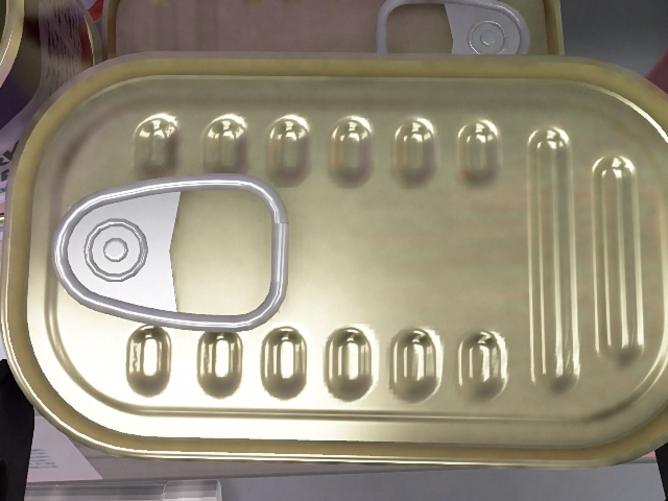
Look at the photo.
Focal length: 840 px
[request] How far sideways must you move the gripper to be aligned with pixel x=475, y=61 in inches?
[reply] 0.7 right
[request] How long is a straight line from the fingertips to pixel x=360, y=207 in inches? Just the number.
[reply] 1.2
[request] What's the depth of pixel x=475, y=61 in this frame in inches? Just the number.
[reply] 4.6
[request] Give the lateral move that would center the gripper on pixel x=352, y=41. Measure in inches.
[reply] 0.3 right
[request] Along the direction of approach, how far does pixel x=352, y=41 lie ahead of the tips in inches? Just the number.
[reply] 3.3
